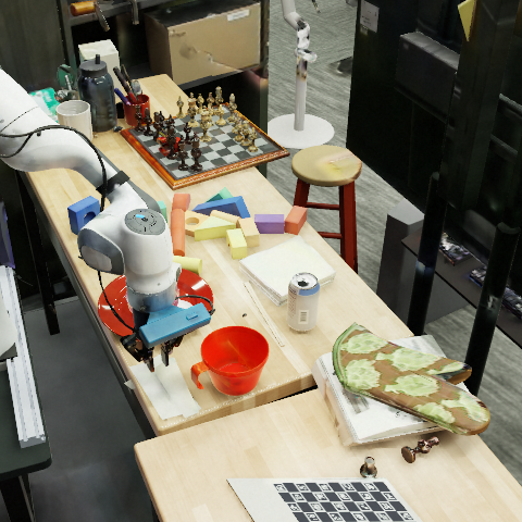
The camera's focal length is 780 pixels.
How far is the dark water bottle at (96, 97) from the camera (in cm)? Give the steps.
Physical span ≈ 16.9 cm
Edges: (94, 78), (100, 132)
Span in the image = √((100 − 94)² + (132 − 78)²) = 54 px
Depth = focal length × physical span ÷ span in the image = 780 × 16.9 ÷ 54 = 244.1 cm
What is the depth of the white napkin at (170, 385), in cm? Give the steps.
Physical span ≈ 7.7 cm
Edges: (149, 397), (183, 379)
Span in the image = √((183 − 149)² + (397 − 379)²) = 38 px
Depth = focal length × physical span ÷ span in the image = 780 × 7.7 ÷ 38 = 158.1 cm
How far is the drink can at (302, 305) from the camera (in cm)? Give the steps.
Physical span ≈ 12.6 cm
Edges: (301, 330), (305, 271)
Span in the image = √((305 − 301)² + (330 − 271)²) = 59 px
Depth = focal length × physical span ÷ span in the image = 780 × 12.6 ÷ 59 = 166.6 cm
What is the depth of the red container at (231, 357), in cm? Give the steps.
Physical span ≈ 13.9 cm
Edges: (218, 390), (245, 326)
Span in the image = √((245 − 218)² + (390 − 326)²) = 69 px
Depth = focal length × physical span ÷ span in the image = 780 × 13.9 ÷ 69 = 157.1 cm
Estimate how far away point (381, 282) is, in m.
2.960
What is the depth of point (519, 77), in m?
1.777
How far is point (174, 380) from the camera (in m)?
1.550
